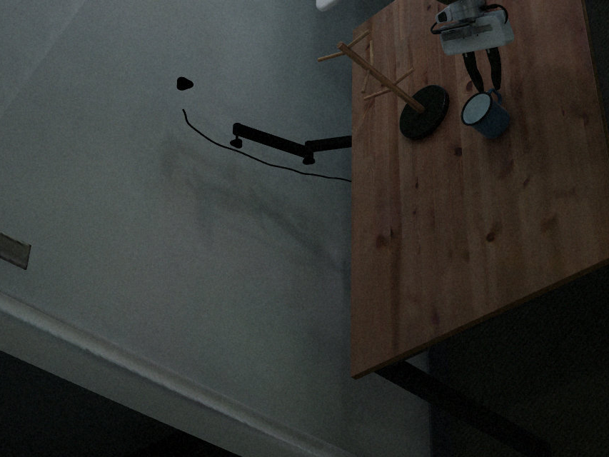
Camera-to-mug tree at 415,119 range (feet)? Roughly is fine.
~9 ft
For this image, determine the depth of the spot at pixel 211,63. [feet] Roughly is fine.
~11 ft
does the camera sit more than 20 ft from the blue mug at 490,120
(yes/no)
no
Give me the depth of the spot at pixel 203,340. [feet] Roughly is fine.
~9 ft
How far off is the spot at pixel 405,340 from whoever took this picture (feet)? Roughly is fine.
~8 ft
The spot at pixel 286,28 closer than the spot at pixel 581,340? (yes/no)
no
